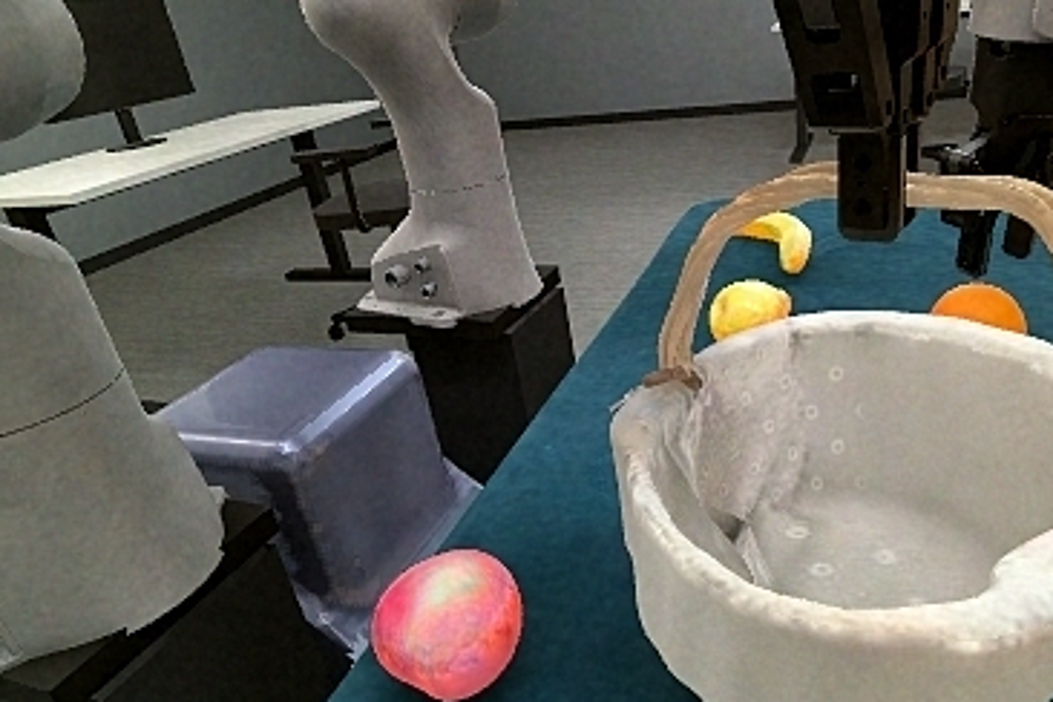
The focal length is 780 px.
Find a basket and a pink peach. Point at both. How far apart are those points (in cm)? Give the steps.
Basket: pixel (999, 539), depth ≈ 38.8 cm
Pink peach: pixel (447, 643), depth ≈ 38.0 cm
Gap in the image plane ≈ 27.8 cm
Depth gap = 38.8 − 38.0 = 0.8 cm
Total distance = √(gap in the image plane² + depth gap²) = √(27.8² + 0.8²) = 27.8 cm
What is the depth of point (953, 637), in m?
0.225
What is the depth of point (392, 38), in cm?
72.2
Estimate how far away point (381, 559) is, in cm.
73.8
